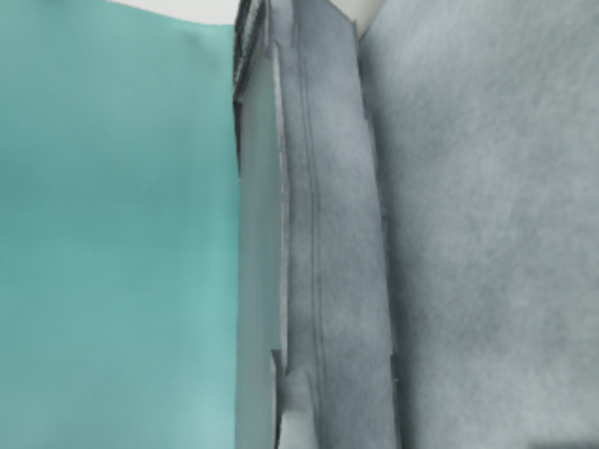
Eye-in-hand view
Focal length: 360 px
[request] Let me check the distance from the spot at (6, 442) to the spot at (522, 198). (Unit: cm) Reply in plain English.
[reply] Best guess: 64.1cm.
[request] depth check: the spot at (122, 278) beyond the spot at (153, 42)?
[reply] no
[request] Between the spot at (566, 329) and the spot at (6, 442), which is nearer the lens? Reply in plain English.
[reply] It's the spot at (566, 329).
